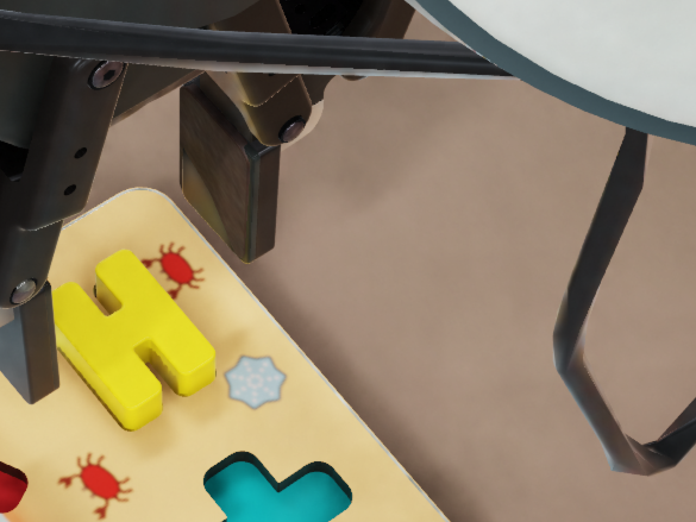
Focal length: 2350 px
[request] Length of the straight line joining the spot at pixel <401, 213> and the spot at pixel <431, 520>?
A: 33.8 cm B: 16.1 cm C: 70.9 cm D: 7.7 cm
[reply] D
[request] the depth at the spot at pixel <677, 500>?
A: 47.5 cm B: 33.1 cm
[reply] A
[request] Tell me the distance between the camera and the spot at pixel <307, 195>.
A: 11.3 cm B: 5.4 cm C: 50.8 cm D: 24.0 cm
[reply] C
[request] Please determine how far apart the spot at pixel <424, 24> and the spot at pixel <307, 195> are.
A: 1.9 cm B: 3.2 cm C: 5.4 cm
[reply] C
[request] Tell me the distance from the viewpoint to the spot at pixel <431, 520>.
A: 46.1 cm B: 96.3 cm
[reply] A
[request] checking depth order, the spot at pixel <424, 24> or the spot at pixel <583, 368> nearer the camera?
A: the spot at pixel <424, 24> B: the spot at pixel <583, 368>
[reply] B
